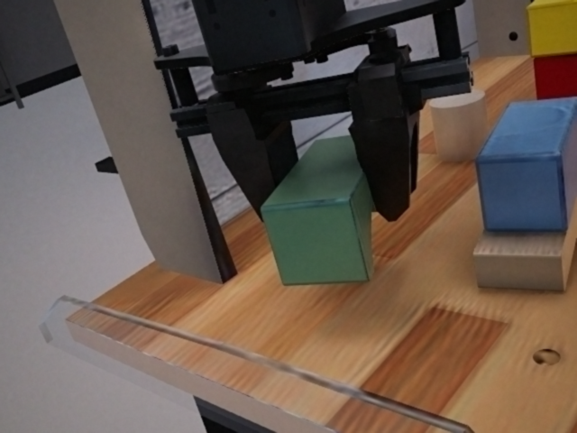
Which of the two, pixel (566,50) or pixel (378,330), is further from the camera? -> That would be pixel (566,50).
Out of pixel (525,383) and the blue block at pixel (514,183), which one is the farther away? -> the blue block at pixel (514,183)
Which sits further from the lens, pixel (558,224) or pixel (527,384)? -> pixel (558,224)
the depth at pixel (353,267)? Measure in inches. -> Roughly 7.9 inches.
What is the distance between pixel (566,50) and the blue block at pixel (514,183), measured point to point? Measure in inches. -> I'd say 7.1 inches.
